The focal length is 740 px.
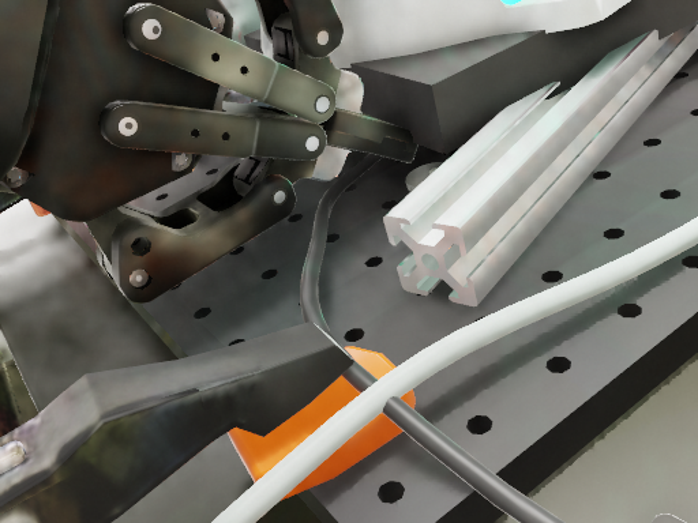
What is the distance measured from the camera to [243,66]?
20.1 centimetres

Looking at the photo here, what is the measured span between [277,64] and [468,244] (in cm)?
7.4

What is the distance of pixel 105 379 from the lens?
0.153m

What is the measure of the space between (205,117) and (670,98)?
176 millimetres

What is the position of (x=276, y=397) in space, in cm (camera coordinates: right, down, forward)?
(-1.6, 2.9, 15.9)

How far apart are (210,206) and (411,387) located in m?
0.106

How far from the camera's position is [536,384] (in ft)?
0.562

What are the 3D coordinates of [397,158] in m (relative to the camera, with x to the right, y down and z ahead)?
(0.016, -0.035, 0.248)

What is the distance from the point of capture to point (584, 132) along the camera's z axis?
24.9 cm

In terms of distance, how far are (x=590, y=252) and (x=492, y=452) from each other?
7.6 cm

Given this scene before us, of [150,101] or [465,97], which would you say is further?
[465,97]

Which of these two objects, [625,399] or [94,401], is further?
[625,399]

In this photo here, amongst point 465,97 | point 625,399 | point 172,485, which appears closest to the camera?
point 625,399

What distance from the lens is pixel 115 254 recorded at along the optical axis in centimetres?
20.8

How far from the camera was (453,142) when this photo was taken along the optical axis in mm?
236

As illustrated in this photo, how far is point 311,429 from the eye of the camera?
0.166m

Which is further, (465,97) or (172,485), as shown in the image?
(465,97)

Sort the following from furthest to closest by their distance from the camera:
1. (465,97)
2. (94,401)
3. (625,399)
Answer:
(465,97)
(625,399)
(94,401)

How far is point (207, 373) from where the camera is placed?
15.5 cm

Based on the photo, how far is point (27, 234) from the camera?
14.21 inches

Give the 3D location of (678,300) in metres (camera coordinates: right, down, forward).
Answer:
(0.081, 0.010, 0.183)

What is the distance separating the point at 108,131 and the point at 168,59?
24 mm

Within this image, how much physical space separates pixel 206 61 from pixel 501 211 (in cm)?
8.8
